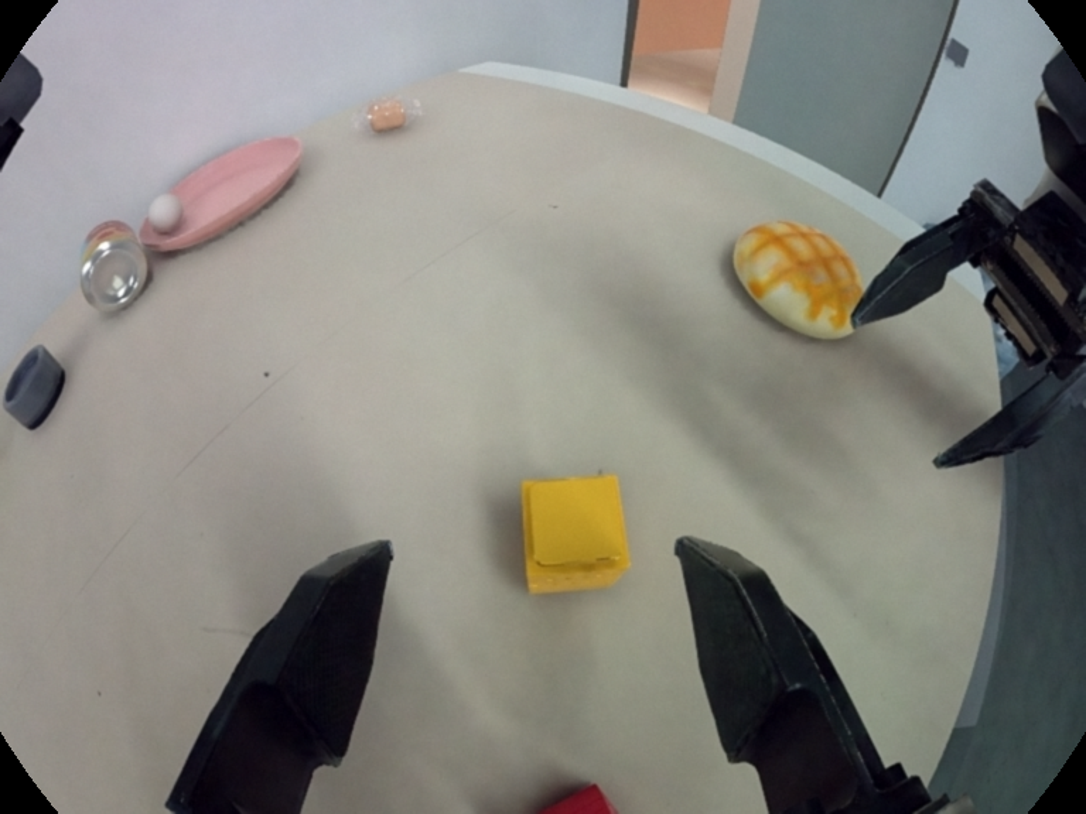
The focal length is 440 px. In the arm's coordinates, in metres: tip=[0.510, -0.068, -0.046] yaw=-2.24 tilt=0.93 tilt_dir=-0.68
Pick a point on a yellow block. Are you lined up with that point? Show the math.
Yellow block: pixel (563, 547)
Going straight down, the gripper lands at: (544, 562)
Gap right in the picture: about 0.005 m
Gap up in the picture: about 0.004 m
Picture right, in the arm's axes = (cos(yaw), sin(yaw)) = (cos(-2.24), sin(-2.24)) = (-0.620, -0.784)
Picture up, in the arm's axes = (-sin(yaw), cos(yaw)) = (0.784, -0.620)
Move = gap right * picture right + gap up * picture up = 0.005 * (-0.620, -0.784) + 0.004 * (0.784, -0.620) = (0.000, -0.006) m
Goal = tip + move = (0.510, -0.068) + (0.000, -0.006) = (0.510, -0.074) m
Distance to move = sqrt(0.000^2 + (-0.006)^2) = 0.006 m
Lined up (within 0.02 m)? 0.006 < 0.02, so yes
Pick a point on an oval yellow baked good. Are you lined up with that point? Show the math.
Oval yellow baked good: pixel (789, 252)
Going straight down, the gripper lands at: (544, 562)
Gap right in the picture: about 0.146 m
Gap up in the picture: about 0.167 m
Picture right, in the arm's axes = (cos(yaw), sin(yaw)) = (cos(-2.24), sin(-2.24)) = (-0.620, -0.784)
Picture up, in the arm's axes = (-sin(yaw), cos(yaw)) = (0.784, -0.620)
Move = gap right * picture right + gap up * picture up = 0.146 * (-0.620, -0.784) + 0.167 * (0.784, -0.620) = (0.040, -0.218) m
Goal = tip + move = (0.510, -0.068) + (0.040, -0.218) = (0.550, -0.286) m
Distance to move = sqrt(0.040^2 + (-0.218)^2) = 0.222 m
Lined up (within 0.02 m)? 0.222 >= 0.02, so no
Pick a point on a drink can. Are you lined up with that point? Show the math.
Drink can: pixel (102, 257)
Going straight down, the gripper lands at: (544, 562)
Gap right in the picture: about -0.356 m
Gap up in the picture: about 0.186 m
Picture right, in the arm's axes = (cos(yaw), sin(yaw)) = (cos(-2.24), sin(-2.24)) = (-0.620, -0.784)
Picture up, in the arm's axes = (-sin(yaw), cos(yaw)) = (0.784, -0.620)
Move = gap right * picture right + gap up * picture up = -0.356 * (-0.620, -0.784) + 0.186 * (0.784, -0.620) = (0.367, 0.164) m
Goal = tip + move = (0.510, -0.068) + (0.367, 0.164) = (0.877, 0.096) m
Distance to move = sqrt(0.367^2 + 0.164^2) = 0.402 m
Lined up (within 0.02 m)? 0.402 >= 0.02, so no
